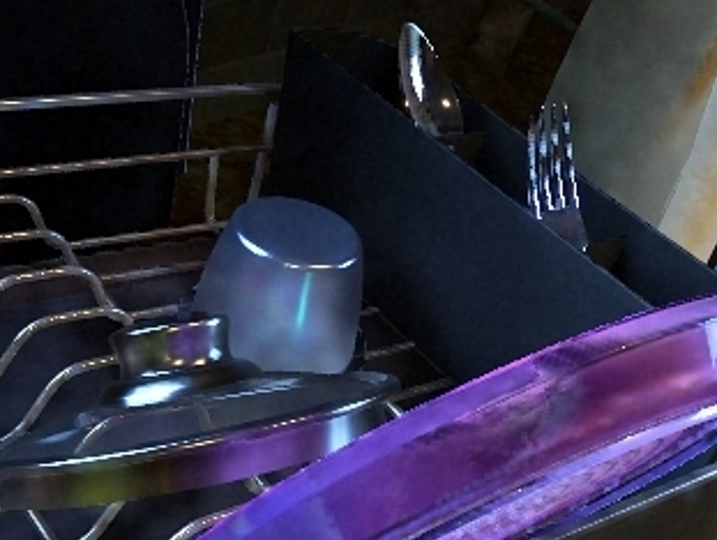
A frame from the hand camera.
Q: Is distance camera to point 510,375 smaller than 60 cm?
A: Yes
Q: Say how far the purple dish near 432,469 is from the metal fork near 570,215. (Unit: cm) No need to be exact.
A: 28 cm
Q: distance from the pan lid near 259,423 to the metal spoon near 416,68, in cm? No need to be exact.
A: 26 cm
